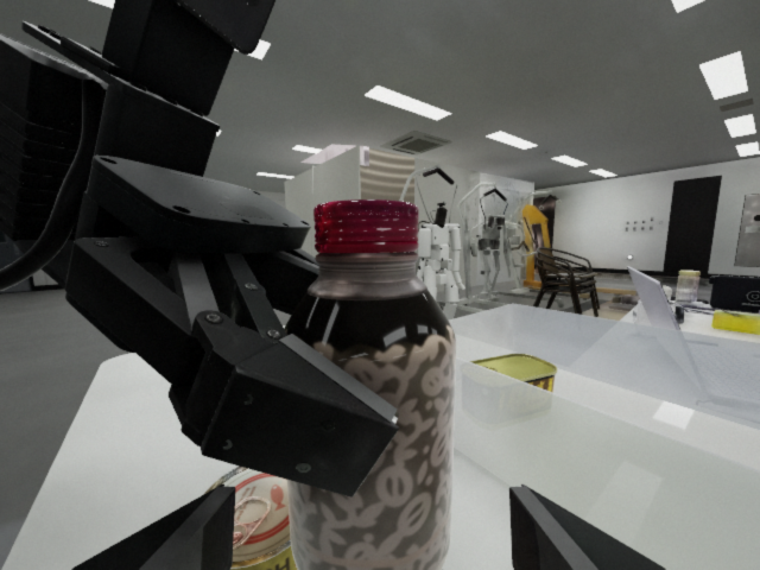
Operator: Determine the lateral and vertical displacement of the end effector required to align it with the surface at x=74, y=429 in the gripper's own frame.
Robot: Left by 32.3 centimeters / down by 4.6 centimeters.
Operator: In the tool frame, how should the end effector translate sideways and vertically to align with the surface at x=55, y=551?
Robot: Left by 20.4 centimeters / down by 7.6 centimeters.
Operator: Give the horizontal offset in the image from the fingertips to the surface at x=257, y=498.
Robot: Left by 7.7 centimeters.
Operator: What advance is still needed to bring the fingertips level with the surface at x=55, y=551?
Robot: 7.3 centimeters.
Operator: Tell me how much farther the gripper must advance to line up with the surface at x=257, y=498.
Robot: 7.2 centimeters.
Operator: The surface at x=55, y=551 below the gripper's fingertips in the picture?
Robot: Yes.
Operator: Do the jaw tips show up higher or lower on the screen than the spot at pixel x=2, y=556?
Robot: Higher.
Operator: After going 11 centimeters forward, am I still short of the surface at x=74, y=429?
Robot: Yes.
